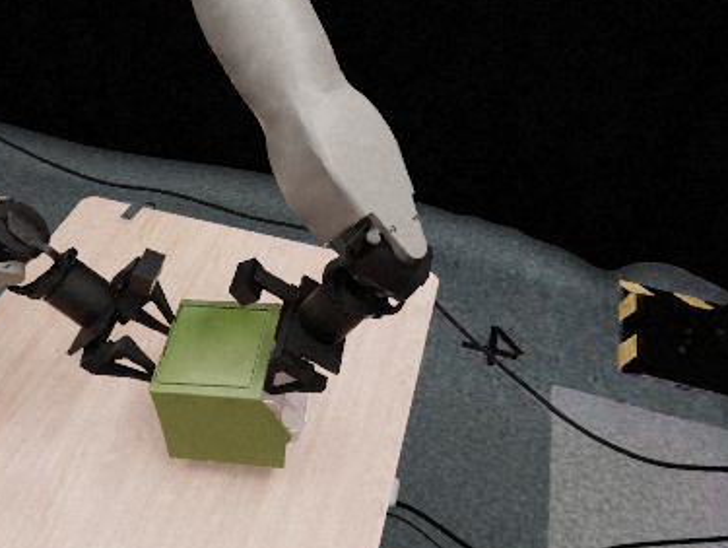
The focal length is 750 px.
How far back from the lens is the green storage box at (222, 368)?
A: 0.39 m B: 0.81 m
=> B
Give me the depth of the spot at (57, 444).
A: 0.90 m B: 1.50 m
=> A
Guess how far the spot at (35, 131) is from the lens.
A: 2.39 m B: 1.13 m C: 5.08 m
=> A
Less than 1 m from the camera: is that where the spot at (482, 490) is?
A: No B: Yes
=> A
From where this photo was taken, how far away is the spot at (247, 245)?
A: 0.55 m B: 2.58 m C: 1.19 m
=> C
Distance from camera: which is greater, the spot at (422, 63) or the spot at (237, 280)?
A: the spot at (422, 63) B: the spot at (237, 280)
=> A
